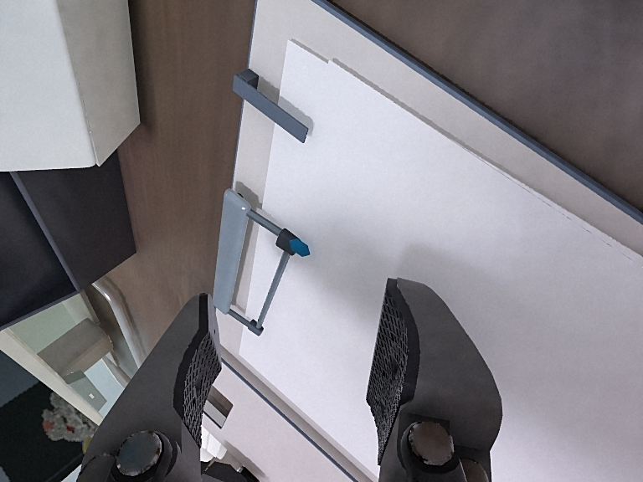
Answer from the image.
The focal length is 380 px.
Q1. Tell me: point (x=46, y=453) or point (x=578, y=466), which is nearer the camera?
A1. point (x=578, y=466)

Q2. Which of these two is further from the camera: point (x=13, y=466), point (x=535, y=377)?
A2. point (x=13, y=466)

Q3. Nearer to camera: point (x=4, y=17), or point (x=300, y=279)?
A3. point (x=4, y=17)

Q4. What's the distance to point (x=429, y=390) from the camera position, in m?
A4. 0.075 meters

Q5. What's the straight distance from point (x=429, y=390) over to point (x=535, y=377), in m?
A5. 0.047 meters

